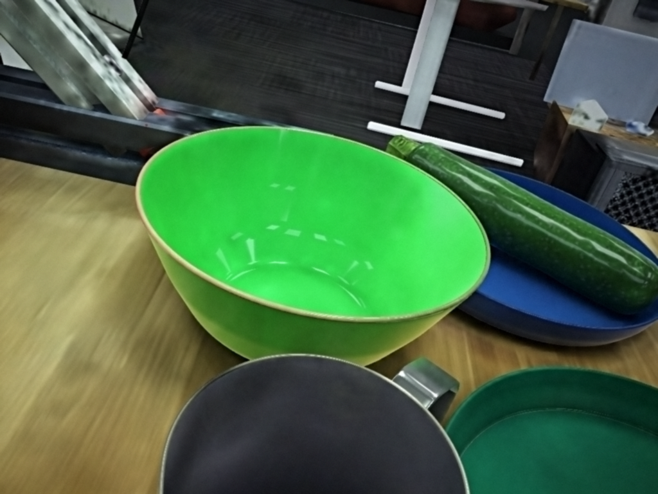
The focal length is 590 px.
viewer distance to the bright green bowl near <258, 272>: 12.7 in.
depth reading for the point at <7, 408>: 8.8 in.
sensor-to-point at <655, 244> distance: 18.3 in.
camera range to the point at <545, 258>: 14.3 in.
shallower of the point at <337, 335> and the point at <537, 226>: The point at <337, 335>.
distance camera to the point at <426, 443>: 6.1 in.
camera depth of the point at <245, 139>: 12.5 in.
